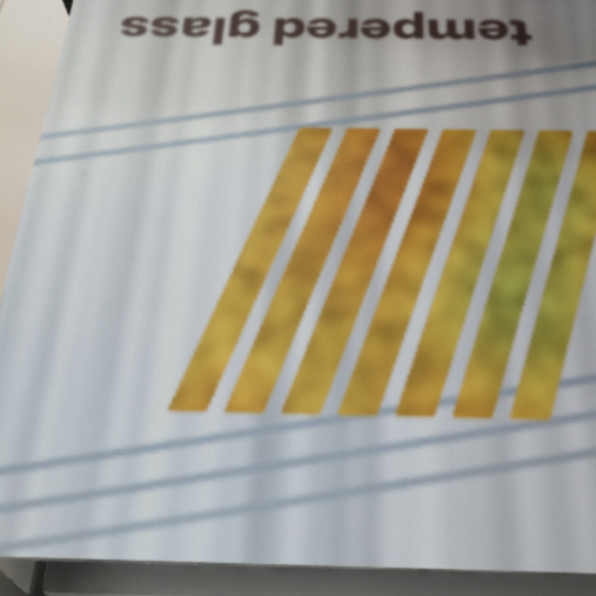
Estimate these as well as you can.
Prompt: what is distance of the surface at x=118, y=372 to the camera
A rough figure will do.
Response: 9 centimeters.

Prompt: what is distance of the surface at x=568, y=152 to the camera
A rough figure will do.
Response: 10 centimeters.

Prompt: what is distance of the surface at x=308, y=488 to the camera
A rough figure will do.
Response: 9 centimeters.

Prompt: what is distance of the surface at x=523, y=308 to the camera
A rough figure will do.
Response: 9 centimeters.

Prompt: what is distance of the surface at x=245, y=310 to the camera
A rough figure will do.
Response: 10 centimeters.

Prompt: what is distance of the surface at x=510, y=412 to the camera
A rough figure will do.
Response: 9 centimeters.

